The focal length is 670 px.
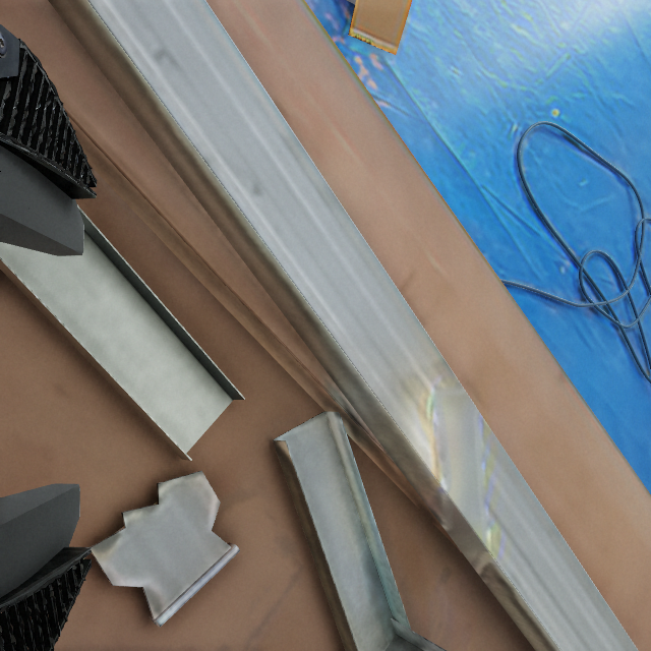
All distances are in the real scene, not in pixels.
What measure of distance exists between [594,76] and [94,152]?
1889 millimetres

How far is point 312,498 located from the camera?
32.4 cm

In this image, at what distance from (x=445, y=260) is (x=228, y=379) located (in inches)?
5.78

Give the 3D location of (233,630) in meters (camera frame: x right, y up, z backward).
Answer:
(-0.040, -0.134, -0.294)

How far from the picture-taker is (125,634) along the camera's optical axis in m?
0.266

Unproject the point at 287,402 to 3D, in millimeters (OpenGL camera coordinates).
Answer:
(-18, -37, -322)

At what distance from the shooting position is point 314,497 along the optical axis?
1.065ft

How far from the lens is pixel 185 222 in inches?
10.96

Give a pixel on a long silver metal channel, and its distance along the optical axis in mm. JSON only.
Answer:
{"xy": [307, 283], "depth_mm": 287}

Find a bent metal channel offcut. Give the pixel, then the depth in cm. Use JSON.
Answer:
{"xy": [322, 496], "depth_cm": 32.8}

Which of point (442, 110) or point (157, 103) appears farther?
point (442, 110)

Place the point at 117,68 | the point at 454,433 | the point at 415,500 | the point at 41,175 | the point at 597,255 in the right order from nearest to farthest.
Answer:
the point at 41,175 → the point at 117,68 → the point at 454,433 → the point at 415,500 → the point at 597,255

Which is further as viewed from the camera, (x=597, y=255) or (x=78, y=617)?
(x=597, y=255)

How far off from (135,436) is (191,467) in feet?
0.095

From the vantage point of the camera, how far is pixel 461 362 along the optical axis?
0.371 meters

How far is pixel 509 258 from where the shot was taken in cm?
155.2

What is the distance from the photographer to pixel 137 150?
0.882 feet

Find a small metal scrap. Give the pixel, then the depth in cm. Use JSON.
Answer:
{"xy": [185, 548], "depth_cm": 27.7}

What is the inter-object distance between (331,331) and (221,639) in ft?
0.465

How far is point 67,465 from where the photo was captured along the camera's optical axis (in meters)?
0.259
